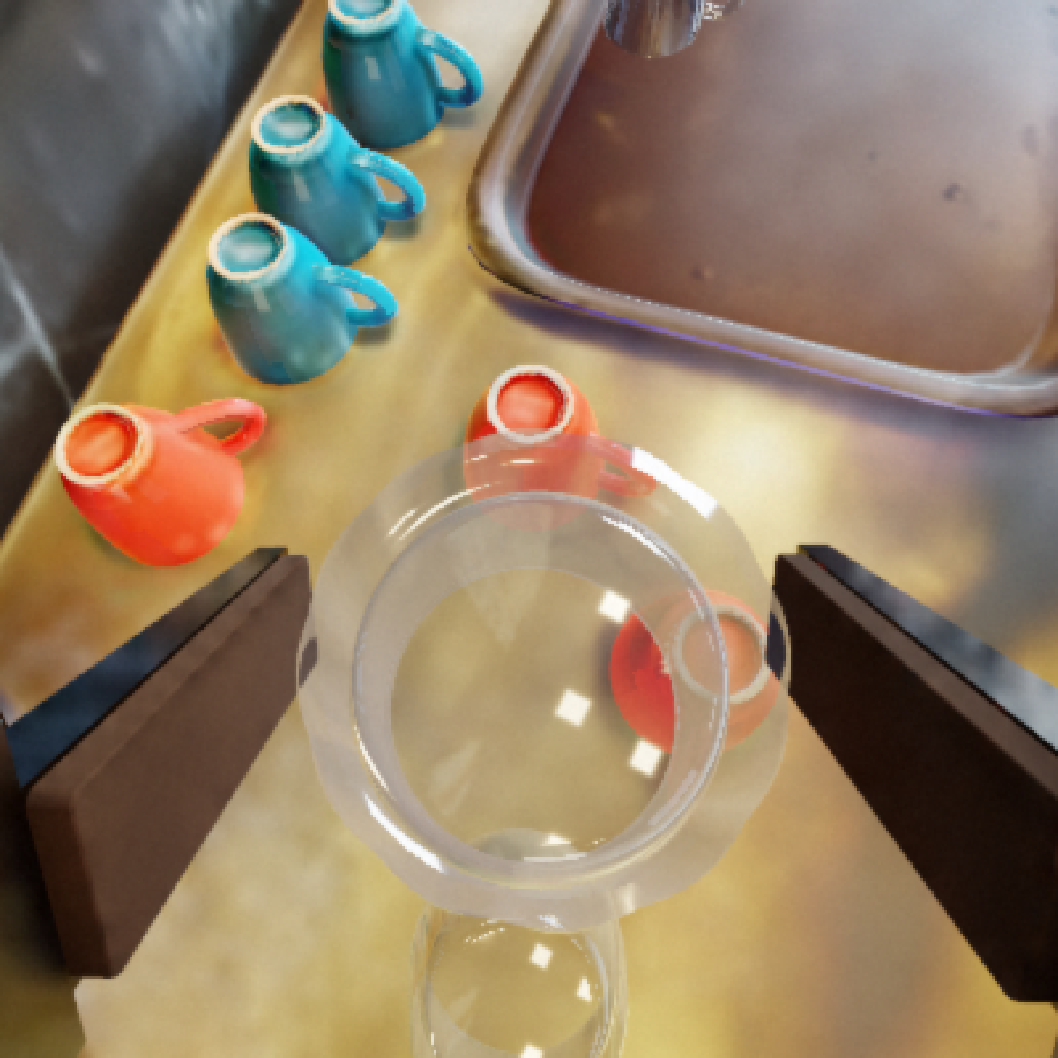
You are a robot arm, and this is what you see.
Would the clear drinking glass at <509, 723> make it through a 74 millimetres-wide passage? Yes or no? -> Yes.
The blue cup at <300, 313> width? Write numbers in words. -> Seventy-one millimetres.
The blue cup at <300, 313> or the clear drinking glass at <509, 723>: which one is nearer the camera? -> The clear drinking glass.
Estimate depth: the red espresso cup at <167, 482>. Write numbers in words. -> Two hundred sixty millimetres.
